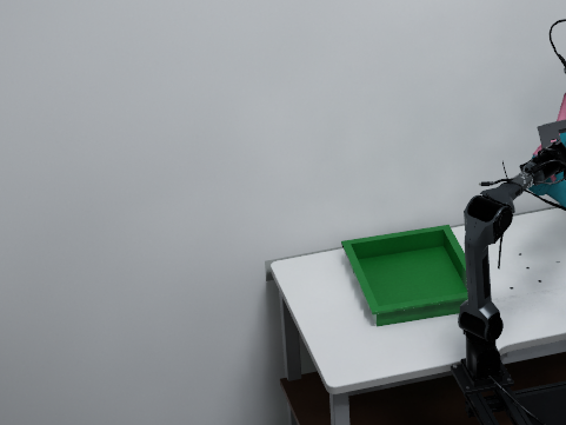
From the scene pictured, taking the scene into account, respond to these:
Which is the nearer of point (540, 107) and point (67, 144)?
point (67, 144)

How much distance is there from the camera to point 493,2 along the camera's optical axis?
441.9cm

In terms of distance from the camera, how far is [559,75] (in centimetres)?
458.1

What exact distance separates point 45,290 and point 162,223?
0.363m

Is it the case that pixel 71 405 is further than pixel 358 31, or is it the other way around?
pixel 71 405

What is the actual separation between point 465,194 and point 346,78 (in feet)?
1.747

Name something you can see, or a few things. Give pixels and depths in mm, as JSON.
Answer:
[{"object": "tub", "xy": [381, 273], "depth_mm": 4531}]

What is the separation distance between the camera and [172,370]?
4.736m

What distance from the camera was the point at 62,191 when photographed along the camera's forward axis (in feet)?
14.338

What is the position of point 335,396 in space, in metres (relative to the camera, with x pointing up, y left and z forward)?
(-0.454, -0.131, 4.167)

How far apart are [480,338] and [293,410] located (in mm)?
825

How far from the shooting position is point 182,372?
474.9 cm

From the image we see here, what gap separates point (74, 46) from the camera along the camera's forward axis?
418.0 cm

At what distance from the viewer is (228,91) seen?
4349 millimetres

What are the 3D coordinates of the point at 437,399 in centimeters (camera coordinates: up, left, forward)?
(-51.5, -42.4, 464.2)

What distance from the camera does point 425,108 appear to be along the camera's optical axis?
4.525m

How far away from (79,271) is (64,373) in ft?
1.082

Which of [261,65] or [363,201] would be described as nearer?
[261,65]
